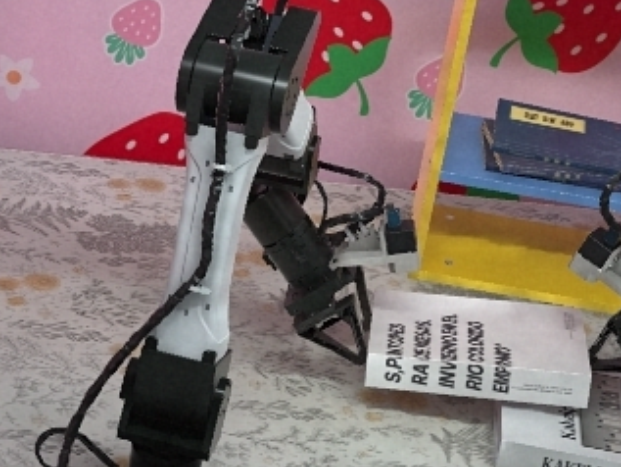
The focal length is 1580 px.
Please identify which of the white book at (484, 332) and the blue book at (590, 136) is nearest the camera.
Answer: the white book
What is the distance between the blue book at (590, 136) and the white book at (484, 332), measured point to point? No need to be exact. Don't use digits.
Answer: thirty-eight centimetres
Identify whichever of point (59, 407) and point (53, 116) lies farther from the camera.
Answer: point (53, 116)
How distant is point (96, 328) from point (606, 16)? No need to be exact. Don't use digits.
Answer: eighty-three centimetres
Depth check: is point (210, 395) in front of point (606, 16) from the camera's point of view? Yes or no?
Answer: yes
